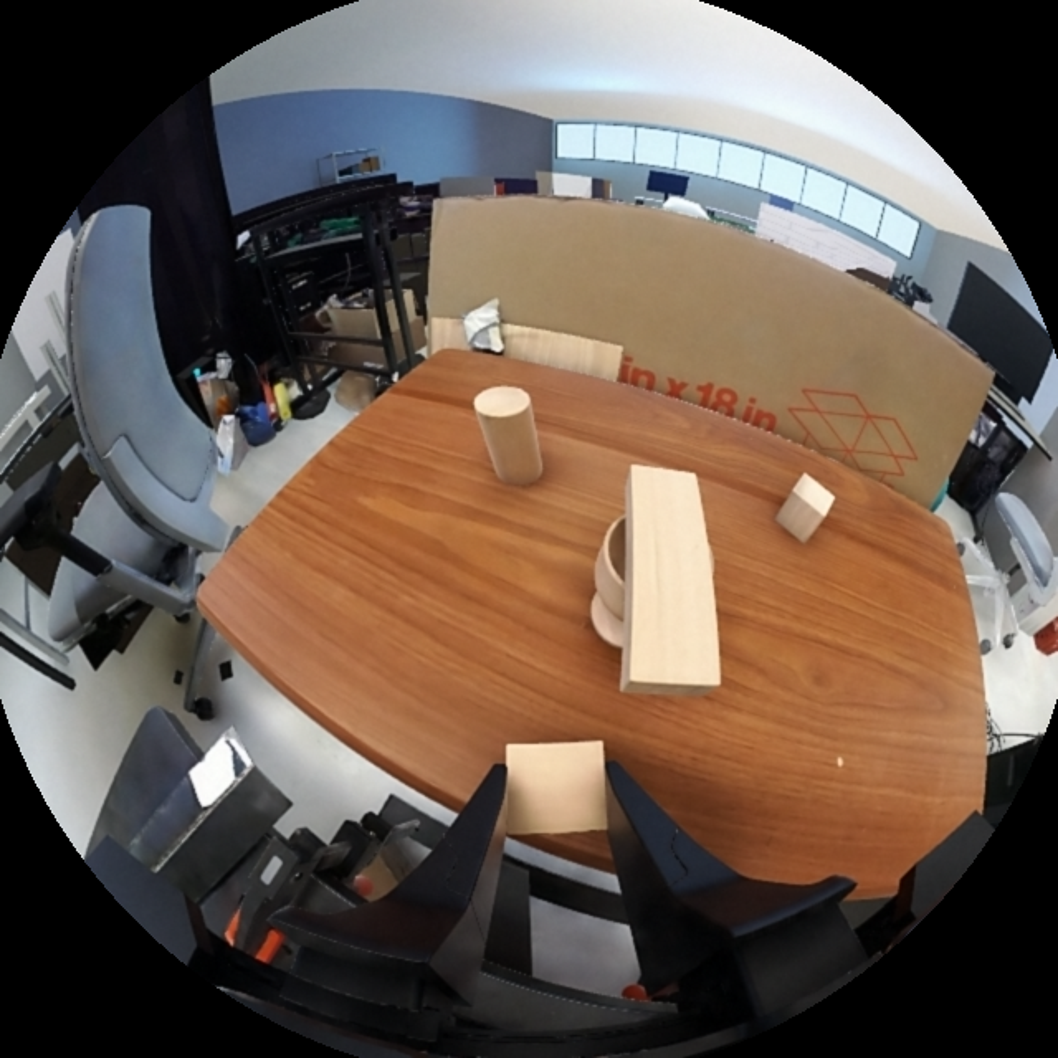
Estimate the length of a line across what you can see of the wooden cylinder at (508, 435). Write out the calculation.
Actual span: about 2.9 cm
Edge pixels: (486, 440), (535, 431)
Span in pixels = sqrt((535 - 486)^2 + (440 - 431)^2) = 50 px
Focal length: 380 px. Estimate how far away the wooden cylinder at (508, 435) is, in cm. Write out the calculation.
Distance = focal length * actual span / span in pixels = 380 * 2.9 / 50 = 22.0 cm
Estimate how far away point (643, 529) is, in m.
0.133
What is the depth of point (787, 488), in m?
0.248
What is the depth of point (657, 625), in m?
0.110
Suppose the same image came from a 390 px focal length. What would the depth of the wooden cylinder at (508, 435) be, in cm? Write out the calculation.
Distance = focal length * actual span / span in pixels = 390 * 2.9 / 50 = 22.6 cm
